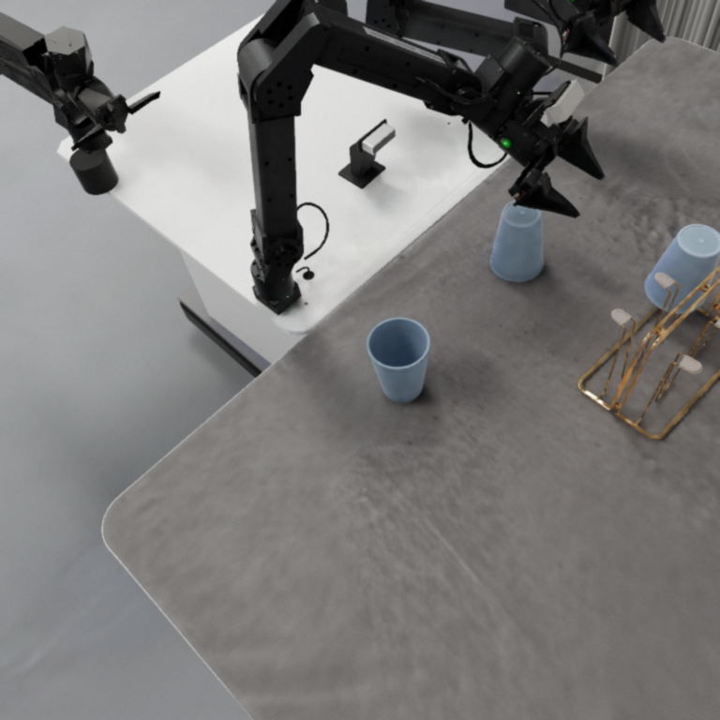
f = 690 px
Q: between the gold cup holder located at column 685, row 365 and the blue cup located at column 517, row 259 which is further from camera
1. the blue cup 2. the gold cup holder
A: 1. the blue cup
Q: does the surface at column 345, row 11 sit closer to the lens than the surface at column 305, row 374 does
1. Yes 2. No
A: 2. No
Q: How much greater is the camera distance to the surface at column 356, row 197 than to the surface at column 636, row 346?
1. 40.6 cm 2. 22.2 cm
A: 2. 22.2 cm
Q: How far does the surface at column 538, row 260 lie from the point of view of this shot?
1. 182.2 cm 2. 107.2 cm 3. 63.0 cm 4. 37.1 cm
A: 2. 107.2 cm
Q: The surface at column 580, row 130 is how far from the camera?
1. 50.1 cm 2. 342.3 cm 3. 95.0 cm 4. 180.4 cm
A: 3. 95.0 cm
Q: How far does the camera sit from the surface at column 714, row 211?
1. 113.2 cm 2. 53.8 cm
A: 1. 113.2 cm
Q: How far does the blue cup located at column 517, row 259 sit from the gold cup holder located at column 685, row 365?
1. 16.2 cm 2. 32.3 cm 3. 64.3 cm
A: 2. 32.3 cm
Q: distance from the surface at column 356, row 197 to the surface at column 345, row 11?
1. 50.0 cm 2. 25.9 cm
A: 1. 50.0 cm
